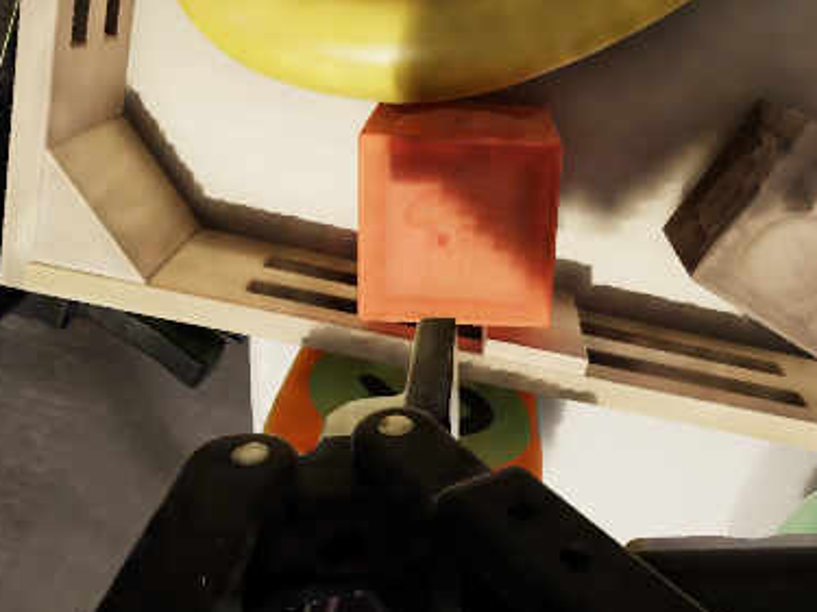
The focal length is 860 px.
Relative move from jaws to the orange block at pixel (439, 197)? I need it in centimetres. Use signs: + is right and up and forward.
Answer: -4.3, +1.3, +6.4
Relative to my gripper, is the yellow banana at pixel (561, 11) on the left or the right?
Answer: left
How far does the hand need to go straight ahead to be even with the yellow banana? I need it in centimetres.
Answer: 7.6
